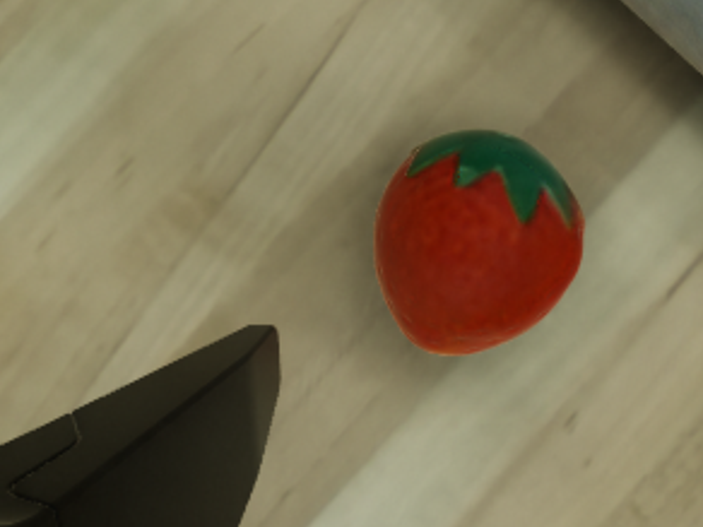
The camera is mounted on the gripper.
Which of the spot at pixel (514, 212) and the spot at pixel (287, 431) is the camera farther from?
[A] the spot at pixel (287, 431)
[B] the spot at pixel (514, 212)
[A] the spot at pixel (287, 431)
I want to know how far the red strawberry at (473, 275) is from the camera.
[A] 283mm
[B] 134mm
[B] 134mm
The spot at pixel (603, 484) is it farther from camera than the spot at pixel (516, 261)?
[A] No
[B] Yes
[B] Yes
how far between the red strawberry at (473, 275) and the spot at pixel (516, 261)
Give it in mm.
9mm
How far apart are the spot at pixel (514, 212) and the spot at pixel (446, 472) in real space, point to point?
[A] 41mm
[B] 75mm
[B] 75mm
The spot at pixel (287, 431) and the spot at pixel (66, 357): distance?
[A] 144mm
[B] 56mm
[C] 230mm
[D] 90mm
[B] 56mm
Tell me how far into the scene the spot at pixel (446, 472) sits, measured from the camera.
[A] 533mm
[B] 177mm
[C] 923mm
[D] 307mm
[B] 177mm
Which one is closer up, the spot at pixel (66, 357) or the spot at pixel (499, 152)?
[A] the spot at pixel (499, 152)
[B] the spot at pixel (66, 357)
[A] the spot at pixel (499, 152)
